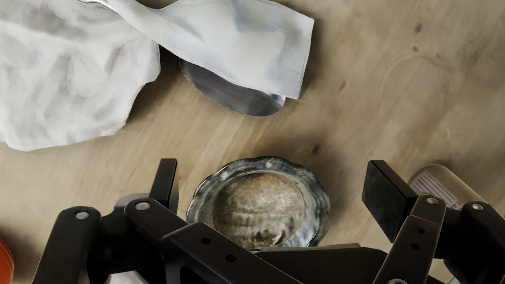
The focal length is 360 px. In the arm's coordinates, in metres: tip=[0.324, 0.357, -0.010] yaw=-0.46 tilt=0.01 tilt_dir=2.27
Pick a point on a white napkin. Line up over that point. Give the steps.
White napkin: pixel (85, 66)
Going straight down, the gripper lands at: (257, 126)
Offset right in the image ≈ -0.107 m
Offset up in the image ≈ 0.038 m
Image right, in the arm's axes = (cos(yaw), sin(yaw)) = (cos(-0.46), sin(-0.46)) = (0.896, -0.444)
Image up, in the arm's axes = (-sin(yaw), cos(yaw)) = (0.444, 0.896)
Move = offset right × image right + offset up × image up = -0.107 × (0.896, -0.444) + 0.038 × (0.444, 0.896) = (-0.079, 0.082) m
Goal = tip + move = (0.324, 0.357) + (-0.079, 0.082) = (0.245, 0.439) m
Distance to move = √((-0.079)² + 0.082²) = 0.114 m
Lined up already (within 0.02 m)? 0.114 ≥ 0.02, so no
